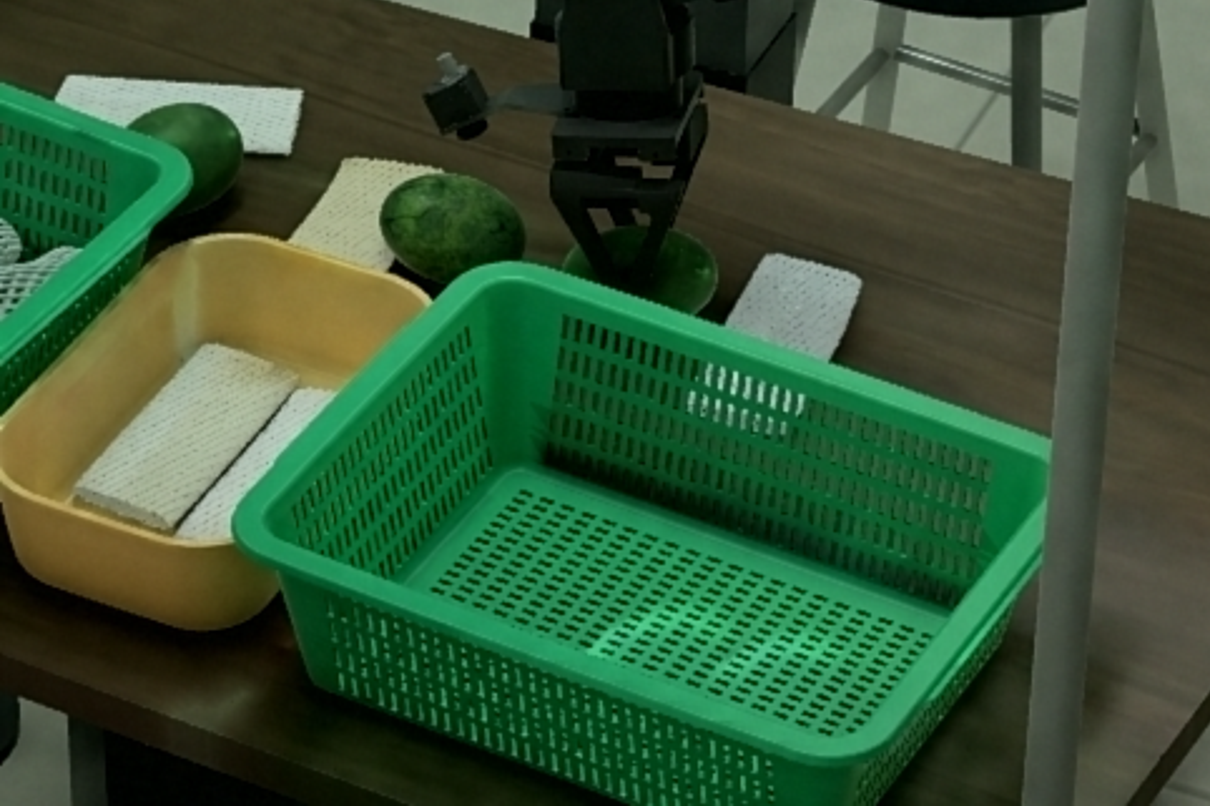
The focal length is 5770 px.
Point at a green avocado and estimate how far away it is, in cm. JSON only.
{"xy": [415, 217], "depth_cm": 303.4}
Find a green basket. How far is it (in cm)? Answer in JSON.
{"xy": [505, 312], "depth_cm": 290.0}
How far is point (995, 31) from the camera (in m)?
4.631
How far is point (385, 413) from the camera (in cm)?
282.1
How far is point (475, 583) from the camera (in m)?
2.862
